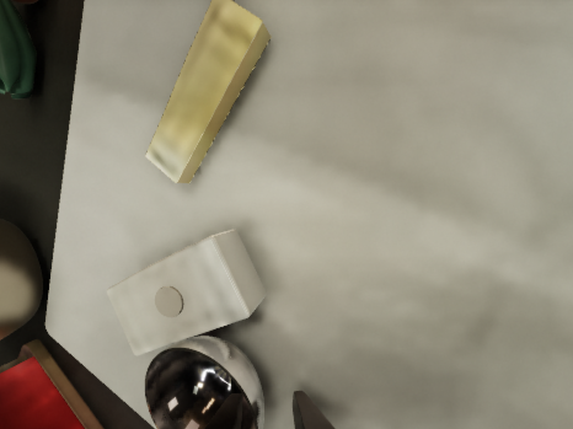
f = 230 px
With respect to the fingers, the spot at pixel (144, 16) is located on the left.
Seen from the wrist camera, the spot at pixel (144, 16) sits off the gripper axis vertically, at 192 mm up.
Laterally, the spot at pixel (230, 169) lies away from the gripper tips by 19 mm to the left.
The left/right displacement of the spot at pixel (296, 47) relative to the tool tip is 12 mm to the right.
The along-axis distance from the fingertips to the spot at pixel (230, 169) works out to 19 mm.
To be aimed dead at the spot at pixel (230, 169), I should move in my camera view up.
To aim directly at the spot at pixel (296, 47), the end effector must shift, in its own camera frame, up.
